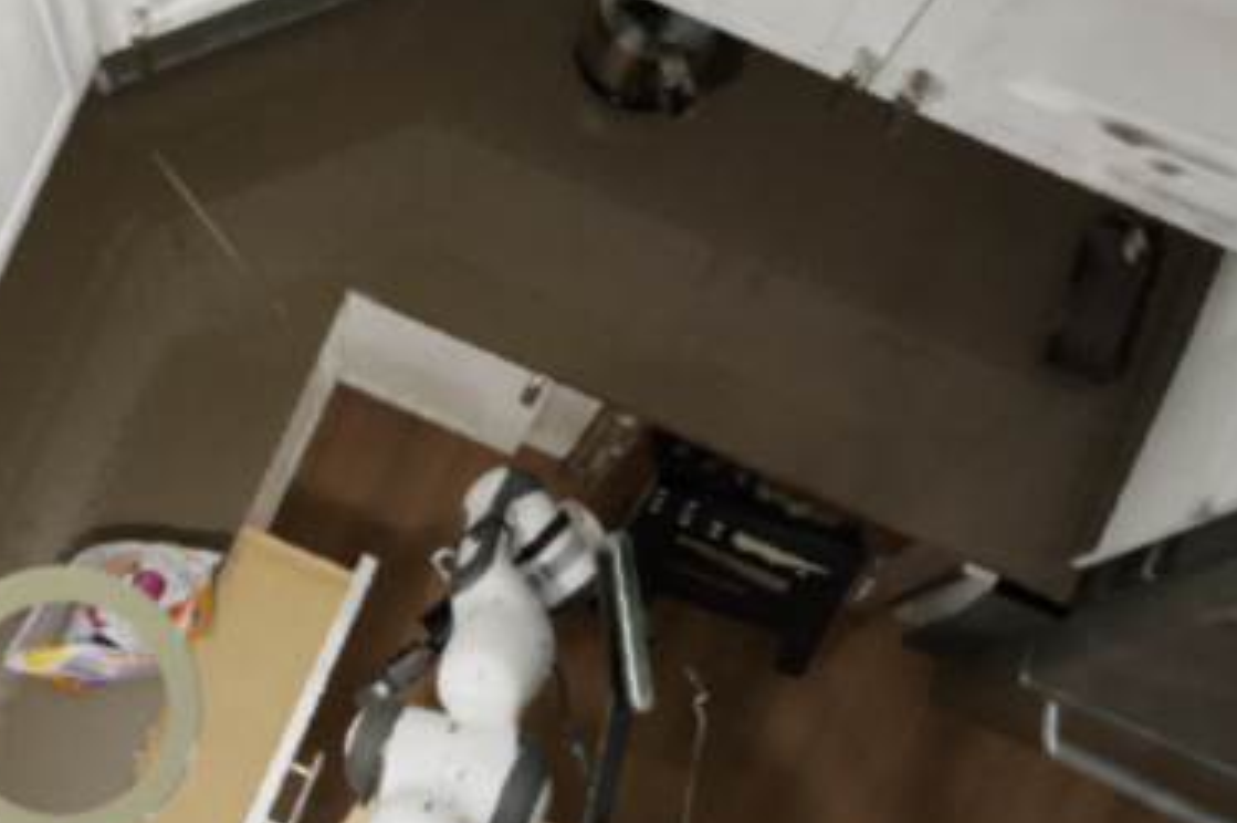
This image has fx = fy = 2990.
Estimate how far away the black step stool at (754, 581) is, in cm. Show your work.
True size ≈ 33.2 cm
Edges: (626, 517), (832, 620)
Size in pixels = √((832 − 626)² + (620 − 517)²) = 230 px
Depth = focal length × true size ÷ size in pixels = 2990 × 33.2 ÷ 230 = 431.6 cm
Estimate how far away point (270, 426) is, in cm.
352.4
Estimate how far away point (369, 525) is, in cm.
443.0
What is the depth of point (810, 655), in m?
4.308
